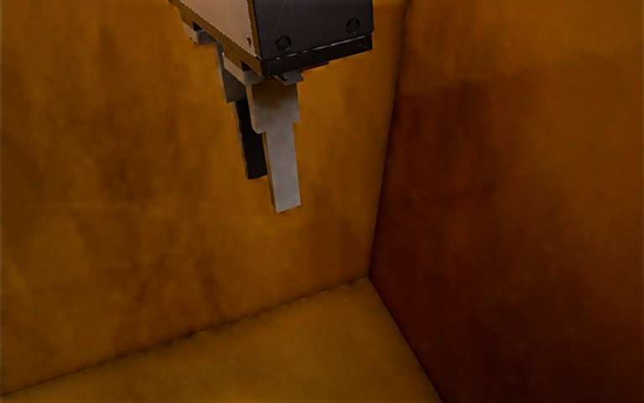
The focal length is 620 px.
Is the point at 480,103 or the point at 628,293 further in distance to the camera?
the point at 480,103

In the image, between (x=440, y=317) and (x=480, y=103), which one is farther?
(x=440, y=317)

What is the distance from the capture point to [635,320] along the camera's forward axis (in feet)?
1.160

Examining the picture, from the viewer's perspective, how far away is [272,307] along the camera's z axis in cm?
68.5

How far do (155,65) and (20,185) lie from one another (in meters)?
0.135

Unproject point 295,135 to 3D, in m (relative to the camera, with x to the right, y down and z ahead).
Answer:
(-0.024, -0.059, 0.561)

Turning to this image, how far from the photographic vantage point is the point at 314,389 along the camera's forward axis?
0.605 meters

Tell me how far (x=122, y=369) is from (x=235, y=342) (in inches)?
4.42

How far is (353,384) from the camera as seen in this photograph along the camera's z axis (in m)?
0.613

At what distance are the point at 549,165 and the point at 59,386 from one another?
0.479m

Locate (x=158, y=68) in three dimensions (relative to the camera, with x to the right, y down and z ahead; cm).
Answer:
(-12.1, -9.9, 46.3)

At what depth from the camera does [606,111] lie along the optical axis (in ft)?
1.140

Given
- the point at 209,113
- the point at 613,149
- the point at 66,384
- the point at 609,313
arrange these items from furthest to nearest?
the point at 66,384
the point at 209,113
the point at 609,313
the point at 613,149

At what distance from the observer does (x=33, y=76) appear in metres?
0.424

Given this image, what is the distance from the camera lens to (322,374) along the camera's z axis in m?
0.619

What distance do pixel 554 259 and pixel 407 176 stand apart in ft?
0.676

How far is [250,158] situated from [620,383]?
0.842 ft

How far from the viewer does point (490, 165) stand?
0.461 meters

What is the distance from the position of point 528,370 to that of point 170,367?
341 millimetres

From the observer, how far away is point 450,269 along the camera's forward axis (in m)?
0.544

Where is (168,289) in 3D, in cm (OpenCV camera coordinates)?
(-14.7, 8.4, 59.6)

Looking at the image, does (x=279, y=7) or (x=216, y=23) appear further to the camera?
(x=216, y=23)

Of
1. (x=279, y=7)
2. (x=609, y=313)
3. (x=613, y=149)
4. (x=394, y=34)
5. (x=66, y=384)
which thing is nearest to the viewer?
(x=279, y=7)
